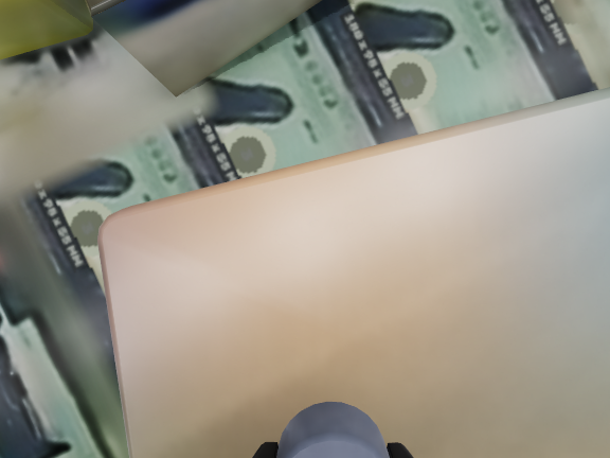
How far does the camera sit from point (450, 210)? Tell me briefly.
Somewhere near 17.5cm.
How much distance lies between point (183, 34) and point (519, 234), point to point? Tell me briefly.
Somewhere around 15.8cm.
Compute the depth of point (136, 315) in camera coordinates. Tell me briefly.
Looks like 18.1cm.
camera to point (37, 48) longer than camera to point (183, 34)? Yes or no?
yes
Compute the depth of point (519, 234) in camera coordinates. Tell me briefly.
17.4cm.
How distant is point (37, 48) from point (136, 315)? Tell me briefly.
About 17.1cm apart.
